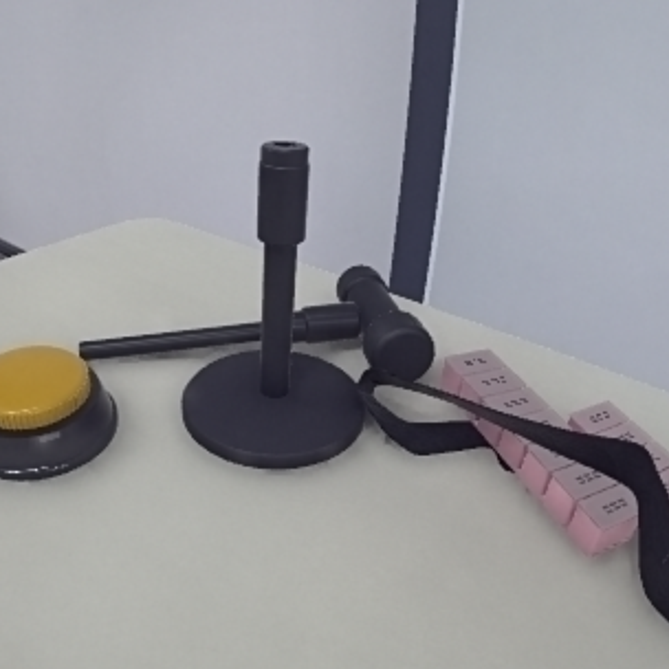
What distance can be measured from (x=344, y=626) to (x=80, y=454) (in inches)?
5.67

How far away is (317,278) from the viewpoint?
473mm

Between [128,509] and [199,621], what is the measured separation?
6.7cm

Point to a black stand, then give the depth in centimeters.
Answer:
(280,388), 30.6 centimeters

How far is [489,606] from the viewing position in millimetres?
219

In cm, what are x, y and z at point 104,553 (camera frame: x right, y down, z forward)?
(-9.1, 9.0, 22.3)

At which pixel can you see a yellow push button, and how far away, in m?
(40, 425), 0.252 m

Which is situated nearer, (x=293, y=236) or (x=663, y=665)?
(x=663, y=665)

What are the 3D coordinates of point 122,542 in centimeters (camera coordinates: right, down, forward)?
(-8.5, 8.7, 23.0)

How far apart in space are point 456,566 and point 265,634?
0.274ft

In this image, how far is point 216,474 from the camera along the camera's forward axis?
10.75 inches

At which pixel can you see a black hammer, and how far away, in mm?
(395, 340), 331 mm

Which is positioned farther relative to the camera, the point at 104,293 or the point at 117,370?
the point at 104,293

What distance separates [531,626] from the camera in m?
0.210

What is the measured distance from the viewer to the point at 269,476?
27.6cm

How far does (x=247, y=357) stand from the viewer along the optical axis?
345 millimetres

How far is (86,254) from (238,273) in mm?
137

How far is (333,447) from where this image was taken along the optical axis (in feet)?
0.941

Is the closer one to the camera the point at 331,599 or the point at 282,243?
the point at 331,599

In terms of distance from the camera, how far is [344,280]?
409mm
